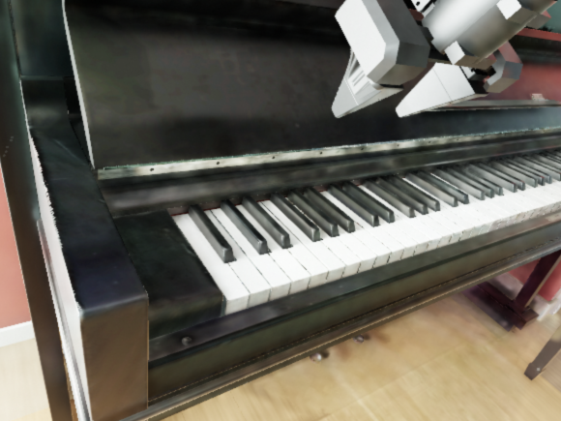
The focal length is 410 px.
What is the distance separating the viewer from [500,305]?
4.948ft

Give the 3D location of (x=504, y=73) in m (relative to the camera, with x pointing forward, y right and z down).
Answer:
(0.337, 0.185, -0.114)

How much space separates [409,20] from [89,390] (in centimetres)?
33.6

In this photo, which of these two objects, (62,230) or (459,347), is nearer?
(62,230)

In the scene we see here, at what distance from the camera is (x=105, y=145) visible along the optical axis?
15.60 inches

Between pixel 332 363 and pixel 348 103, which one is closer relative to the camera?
pixel 348 103

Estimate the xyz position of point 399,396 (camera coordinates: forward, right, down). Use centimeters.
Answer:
(119.4, 35.1, 54.5)

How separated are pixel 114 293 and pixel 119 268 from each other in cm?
2.5

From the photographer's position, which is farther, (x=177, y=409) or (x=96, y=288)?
(x=177, y=409)

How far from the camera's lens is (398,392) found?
1204 millimetres

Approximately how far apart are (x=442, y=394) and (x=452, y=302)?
17.89 inches

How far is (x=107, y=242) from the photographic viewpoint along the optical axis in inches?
12.06

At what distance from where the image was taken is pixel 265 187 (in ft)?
1.680

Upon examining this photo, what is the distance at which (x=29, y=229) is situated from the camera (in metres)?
0.536

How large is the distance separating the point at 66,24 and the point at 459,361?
4.663 feet

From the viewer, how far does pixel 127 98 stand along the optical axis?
41.0cm

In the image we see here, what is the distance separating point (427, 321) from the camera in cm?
147.7
